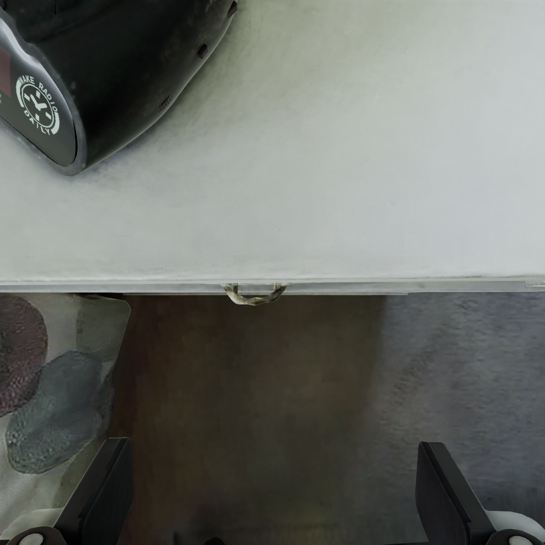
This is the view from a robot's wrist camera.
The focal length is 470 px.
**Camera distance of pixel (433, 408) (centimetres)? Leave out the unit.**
84.8

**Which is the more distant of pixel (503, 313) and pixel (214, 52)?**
pixel (503, 313)

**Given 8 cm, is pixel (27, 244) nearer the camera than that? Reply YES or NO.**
NO

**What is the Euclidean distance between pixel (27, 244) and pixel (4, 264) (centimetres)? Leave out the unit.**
1.1

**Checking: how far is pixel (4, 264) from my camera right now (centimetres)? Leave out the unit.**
17.8

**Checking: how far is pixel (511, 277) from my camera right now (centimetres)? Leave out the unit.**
17.7

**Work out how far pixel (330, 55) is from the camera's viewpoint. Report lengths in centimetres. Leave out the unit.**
18.1

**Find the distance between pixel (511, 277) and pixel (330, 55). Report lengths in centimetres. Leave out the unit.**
10.8

